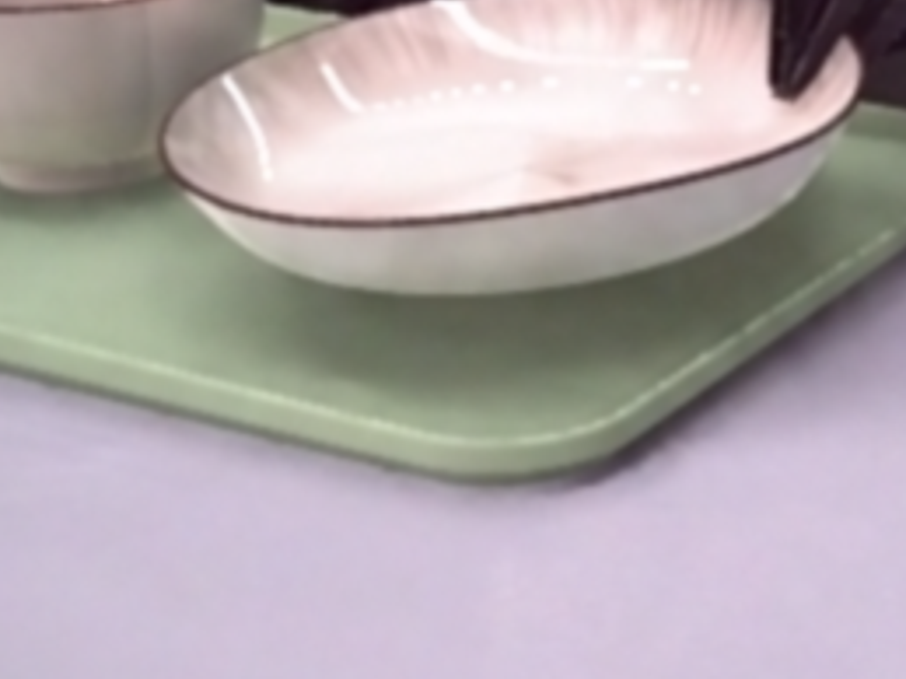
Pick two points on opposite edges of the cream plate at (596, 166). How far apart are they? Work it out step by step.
Physical size ≈ 17.4 cm
Opposite edges: (175, 181), (860, 96)
Apparent size = √((860 − 175)² + (181 − 96)²) = 690 px
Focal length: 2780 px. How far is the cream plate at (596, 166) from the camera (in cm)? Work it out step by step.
Distance = focal length × physical size ÷ apparent size = 2780 × 17.4 ÷ 690 = 70.1 cm
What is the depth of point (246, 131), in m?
0.746
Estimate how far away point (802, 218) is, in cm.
77.6
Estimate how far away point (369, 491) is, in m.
0.626
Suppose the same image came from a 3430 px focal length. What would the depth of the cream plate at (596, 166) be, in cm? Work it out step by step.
Distance = focal length × physical size ÷ apparent size = 3430 × 17.4 ÷ 690 = 86.5 cm
